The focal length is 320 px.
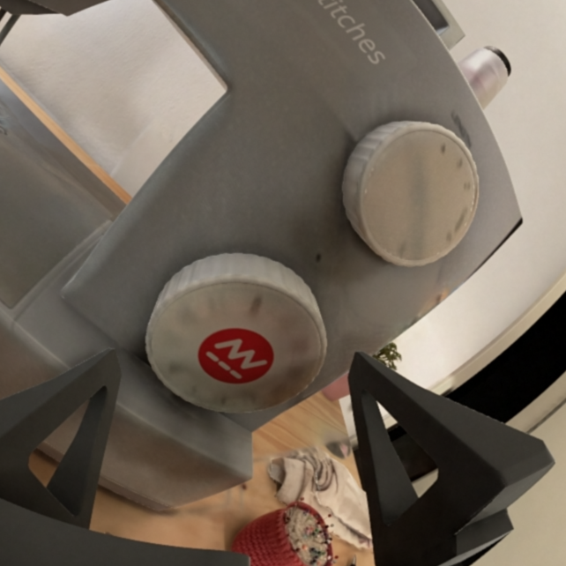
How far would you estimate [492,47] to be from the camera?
0.166m

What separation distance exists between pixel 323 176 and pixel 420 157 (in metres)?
0.037

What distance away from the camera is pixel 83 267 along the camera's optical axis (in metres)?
0.117

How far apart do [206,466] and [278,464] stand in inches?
7.88

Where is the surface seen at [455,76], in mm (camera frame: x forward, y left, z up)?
(99, -75, 82)

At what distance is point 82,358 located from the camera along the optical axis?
11.0 cm

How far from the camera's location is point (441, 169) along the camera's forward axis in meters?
0.099

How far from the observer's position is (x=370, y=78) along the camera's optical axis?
98mm

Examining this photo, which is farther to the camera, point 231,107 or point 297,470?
point 297,470

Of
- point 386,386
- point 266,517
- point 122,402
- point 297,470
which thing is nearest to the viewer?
point 386,386

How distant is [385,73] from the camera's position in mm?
97

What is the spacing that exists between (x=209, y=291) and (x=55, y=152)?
0.181 meters

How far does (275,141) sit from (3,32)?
0.205m

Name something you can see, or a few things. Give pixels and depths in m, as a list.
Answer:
- grey sewing machine (14, 242): 0.107 m

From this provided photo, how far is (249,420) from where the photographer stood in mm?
170

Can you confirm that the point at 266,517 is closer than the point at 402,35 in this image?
No

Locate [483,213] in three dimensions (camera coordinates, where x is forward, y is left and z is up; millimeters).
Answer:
(131, -98, 31)

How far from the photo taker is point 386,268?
137mm
